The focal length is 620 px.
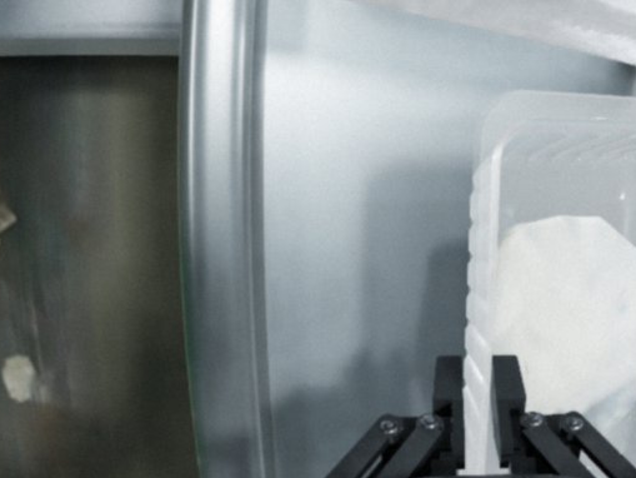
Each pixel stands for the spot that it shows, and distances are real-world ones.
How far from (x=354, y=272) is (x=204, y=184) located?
0.225 ft

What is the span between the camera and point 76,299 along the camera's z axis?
949 millimetres

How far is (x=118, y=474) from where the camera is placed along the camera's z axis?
1.02m

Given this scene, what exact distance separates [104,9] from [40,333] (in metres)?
0.55

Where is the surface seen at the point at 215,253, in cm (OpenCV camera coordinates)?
(-3.3, 0.5, 19.9)

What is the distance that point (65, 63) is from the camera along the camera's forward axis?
0.88 metres

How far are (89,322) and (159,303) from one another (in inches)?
4.75

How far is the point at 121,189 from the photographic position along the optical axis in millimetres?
935

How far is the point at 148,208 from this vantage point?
95.0 cm

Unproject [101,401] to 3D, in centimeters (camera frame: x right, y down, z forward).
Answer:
(-36.6, 27.3, 98.7)

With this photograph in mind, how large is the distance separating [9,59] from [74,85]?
115 mm

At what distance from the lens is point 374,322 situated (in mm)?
238

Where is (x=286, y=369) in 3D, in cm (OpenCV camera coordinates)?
(-1.3, 4.9, 23.3)

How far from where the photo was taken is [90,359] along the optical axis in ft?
3.19

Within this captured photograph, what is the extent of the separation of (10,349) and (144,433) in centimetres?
26.1

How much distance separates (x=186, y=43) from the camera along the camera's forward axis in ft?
0.61

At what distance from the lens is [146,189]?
0.94m
